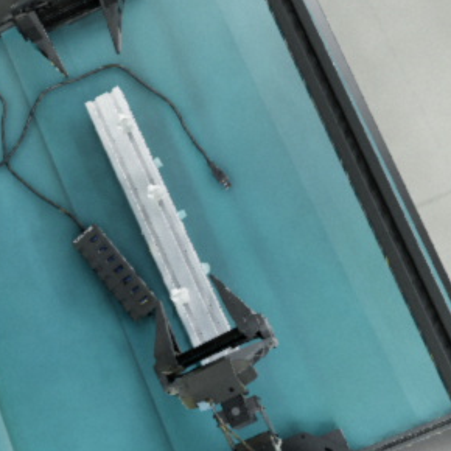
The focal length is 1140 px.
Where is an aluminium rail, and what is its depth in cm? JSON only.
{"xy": [204, 322], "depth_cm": 169.5}
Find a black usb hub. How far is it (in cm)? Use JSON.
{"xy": [109, 272], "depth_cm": 175.2}
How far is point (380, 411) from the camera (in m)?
1.643
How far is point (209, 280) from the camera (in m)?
1.733
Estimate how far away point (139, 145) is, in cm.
176.0
